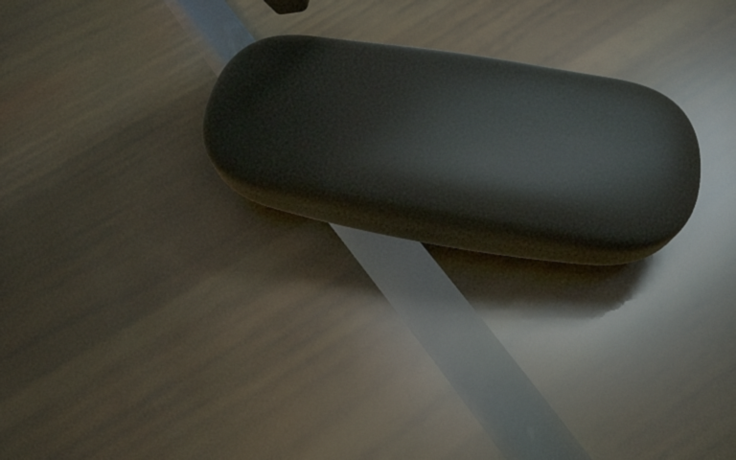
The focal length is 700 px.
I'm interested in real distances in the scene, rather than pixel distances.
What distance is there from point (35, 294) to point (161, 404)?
6.3cm

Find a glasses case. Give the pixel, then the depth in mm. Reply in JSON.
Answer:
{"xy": [557, 199], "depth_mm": 208}

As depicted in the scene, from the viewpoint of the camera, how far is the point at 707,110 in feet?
0.84

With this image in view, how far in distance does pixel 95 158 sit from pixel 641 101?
19.7cm

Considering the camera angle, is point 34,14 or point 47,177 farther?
point 34,14

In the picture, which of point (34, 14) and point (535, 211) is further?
point (34, 14)

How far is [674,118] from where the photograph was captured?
0.22 metres

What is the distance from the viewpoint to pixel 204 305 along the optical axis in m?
0.24

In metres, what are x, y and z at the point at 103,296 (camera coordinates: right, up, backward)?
(-0.092, -0.023, -0.244)

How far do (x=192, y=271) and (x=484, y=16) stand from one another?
15.3 cm

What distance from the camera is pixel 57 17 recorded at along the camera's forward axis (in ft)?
0.98

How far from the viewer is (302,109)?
22.6 centimetres

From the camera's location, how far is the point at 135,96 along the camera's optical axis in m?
0.28

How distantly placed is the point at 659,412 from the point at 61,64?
25.9 centimetres

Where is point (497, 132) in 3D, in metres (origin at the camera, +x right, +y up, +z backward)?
(0.040, 0.030, -0.216)

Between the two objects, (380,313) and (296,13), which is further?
(296,13)

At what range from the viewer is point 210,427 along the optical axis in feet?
0.73

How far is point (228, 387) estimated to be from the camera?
228 mm
